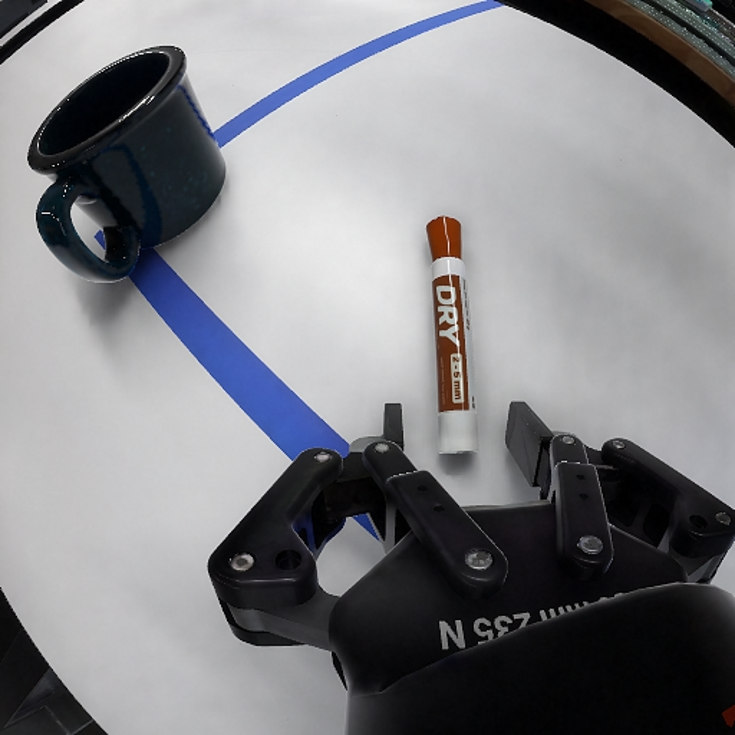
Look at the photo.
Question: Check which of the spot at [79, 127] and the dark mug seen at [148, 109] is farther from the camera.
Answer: The spot at [79, 127]

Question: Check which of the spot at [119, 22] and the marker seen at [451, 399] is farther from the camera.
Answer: The spot at [119, 22]

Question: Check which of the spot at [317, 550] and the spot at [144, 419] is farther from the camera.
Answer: The spot at [144, 419]

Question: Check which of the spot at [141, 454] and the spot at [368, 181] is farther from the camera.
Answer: The spot at [368, 181]

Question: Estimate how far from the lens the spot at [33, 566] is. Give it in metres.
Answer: 0.155 metres

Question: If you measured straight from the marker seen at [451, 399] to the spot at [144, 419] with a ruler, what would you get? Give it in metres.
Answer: 0.157 metres

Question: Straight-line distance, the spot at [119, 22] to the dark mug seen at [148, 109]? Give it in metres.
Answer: 0.650 metres

